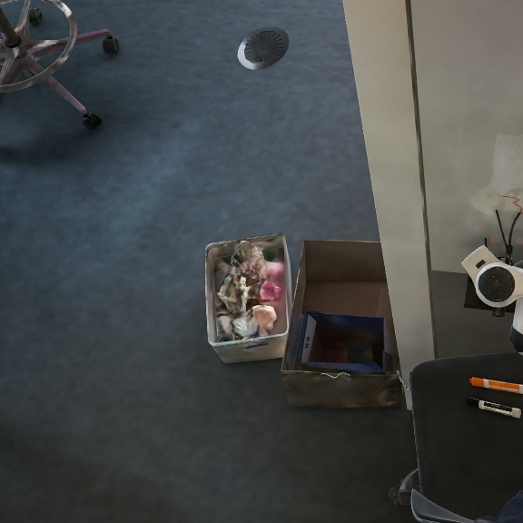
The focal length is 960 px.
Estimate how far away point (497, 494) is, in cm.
210.7
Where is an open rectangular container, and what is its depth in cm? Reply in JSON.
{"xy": [241, 323], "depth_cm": 307.3}
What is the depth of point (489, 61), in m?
1.579
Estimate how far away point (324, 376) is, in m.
2.853
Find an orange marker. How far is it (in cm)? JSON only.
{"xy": [492, 385], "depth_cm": 221.9}
